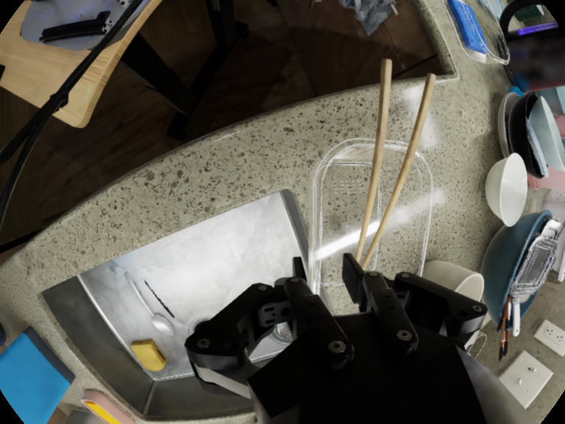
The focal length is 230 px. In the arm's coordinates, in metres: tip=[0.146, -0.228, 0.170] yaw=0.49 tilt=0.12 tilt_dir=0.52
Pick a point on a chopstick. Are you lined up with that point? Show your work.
Chopstick: pixel (416, 137)
Spot straight below the gripper: (279, 207)
Offset right in the picture ≈ 0.093 m
Offset up in the picture ≈ 0.101 m
Picture right, in the arm's axes = (cos(yaw), sin(yaw)) = (cos(0.49), sin(0.49)) = (0.882, 0.471)
Picture up, in the arm's axes = (-sin(yaw), cos(yaw)) = (-0.471, 0.882)
Move = offset right × picture right + offset up × picture up = 0.093 × (0.882, 0.471) + 0.101 × (-0.471, 0.882) = (0.034, 0.133) m
Target = tip + move = (0.146, -0.228) + (0.034, 0.133) = (0.180, -0.095) m
Length of the move = √(0.034² + 0.133²) = 0.137 m
Lined up (within 0.02 m)? 0.137 ≥ 0.02, so no
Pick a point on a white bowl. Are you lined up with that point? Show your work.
White bowl: pixel (510, 174)
Spot straight below the gripper: (279, 207)
Offset right in the picture ≈ 0.421 m
Offset up in the picture ≈ 0.077 m
Picture right, in the arm's axes = (cos(yaw), sin(yaw)) = (cos(0.49), sin(0.49)) = (0.882, 0.471)
Picture up, in the arm's axes = (-sin(yaw), cos(yaw)) = (-0.471, 0.882)
Move = offset right × picture right + offset up × picture up = 0.421 × (0.882, 0.471) + 0.077 × (-0.471, 0.882) = (0.335, 0.266) m
Target = tip + move = (0.146, -0.228) + (0.335, 0.266) = (0.481, 0.038) m
Length of the move = √(0.335² + 0.266²) = 0.428 m
Lined up (within 0.02 m)? 0.428 ≥ 0.02, so no
